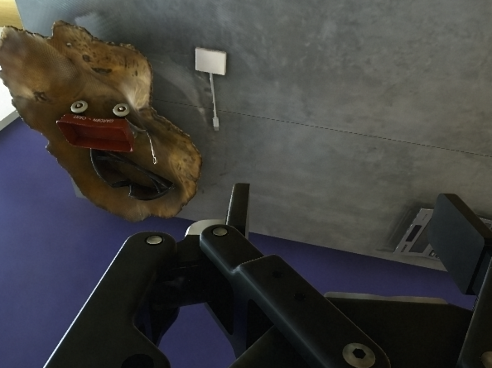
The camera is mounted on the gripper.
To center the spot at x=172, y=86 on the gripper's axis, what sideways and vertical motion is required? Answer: 0.16 meters left, 0.03 meters down.
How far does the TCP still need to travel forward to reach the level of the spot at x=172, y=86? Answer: 0.39 meters.
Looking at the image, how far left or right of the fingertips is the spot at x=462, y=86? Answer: 0.18 meters right.
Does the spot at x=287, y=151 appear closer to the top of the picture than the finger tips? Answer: Yes.
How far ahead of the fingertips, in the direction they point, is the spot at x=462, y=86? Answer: 0.32 meters.
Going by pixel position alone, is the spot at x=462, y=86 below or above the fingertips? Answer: Above.
